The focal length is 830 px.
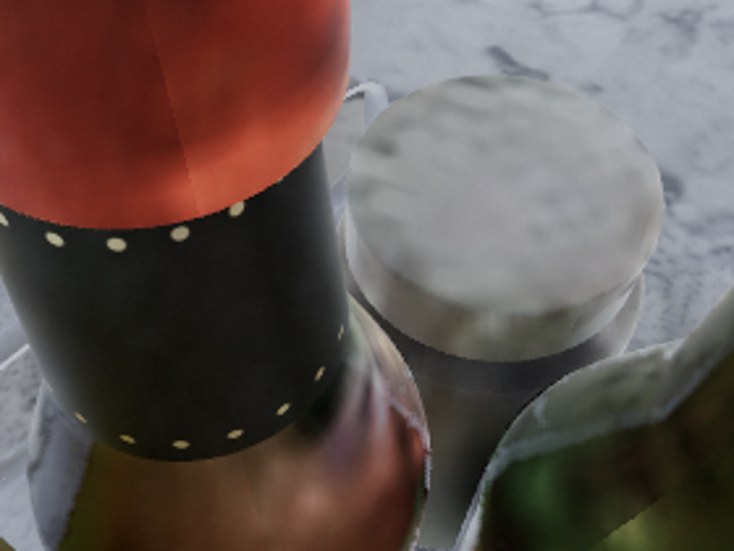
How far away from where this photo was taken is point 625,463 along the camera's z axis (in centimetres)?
8.2

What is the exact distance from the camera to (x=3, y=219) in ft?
0.154

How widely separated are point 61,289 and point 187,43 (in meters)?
0.022

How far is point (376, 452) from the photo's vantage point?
0.272 ft

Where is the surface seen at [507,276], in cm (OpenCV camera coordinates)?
(1.9, 0.0, 11.4)

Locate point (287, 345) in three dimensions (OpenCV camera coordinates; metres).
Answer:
(-0.006, 0.005, 0.061)

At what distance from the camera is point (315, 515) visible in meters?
0.078

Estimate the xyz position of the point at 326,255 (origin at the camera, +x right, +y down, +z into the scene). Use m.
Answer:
(-0.003, -0.001, 0.061)

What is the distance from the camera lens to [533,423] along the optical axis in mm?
102

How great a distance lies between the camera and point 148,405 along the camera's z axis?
2.35 inches

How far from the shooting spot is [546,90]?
13.5 cm

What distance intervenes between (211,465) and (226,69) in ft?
0.135

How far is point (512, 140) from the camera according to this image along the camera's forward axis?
0.420 feet

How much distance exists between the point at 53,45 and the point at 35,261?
19 millimetres

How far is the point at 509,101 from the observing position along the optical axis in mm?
133
